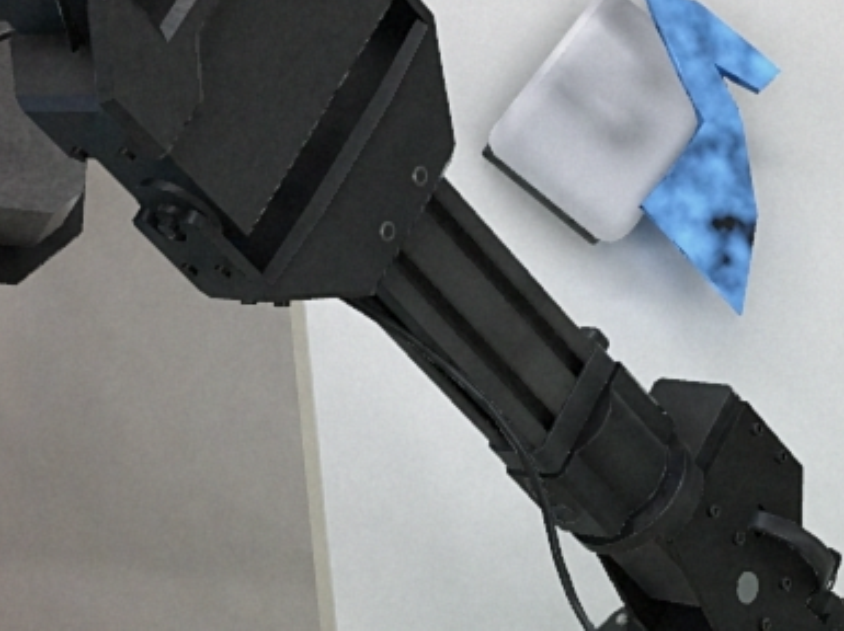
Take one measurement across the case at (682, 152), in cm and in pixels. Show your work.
Real size ≈ 10.9 cm
Edges: (552, 51), (756, 209)
Apparent size = √((756 - 552)² + (209 - 51)²) = 258 px
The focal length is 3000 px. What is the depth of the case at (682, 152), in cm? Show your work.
Distance = focal length × real size / apparent size = 3000 × 10.9 / 258 = 126.7 cm
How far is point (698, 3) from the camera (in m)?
1.293
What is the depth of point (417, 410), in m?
1.233
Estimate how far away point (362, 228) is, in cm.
84.0
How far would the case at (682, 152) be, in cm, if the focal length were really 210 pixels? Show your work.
Distance = focal length × real size / apparent size = 210 × 10.9 / 258 = 8.9 cm
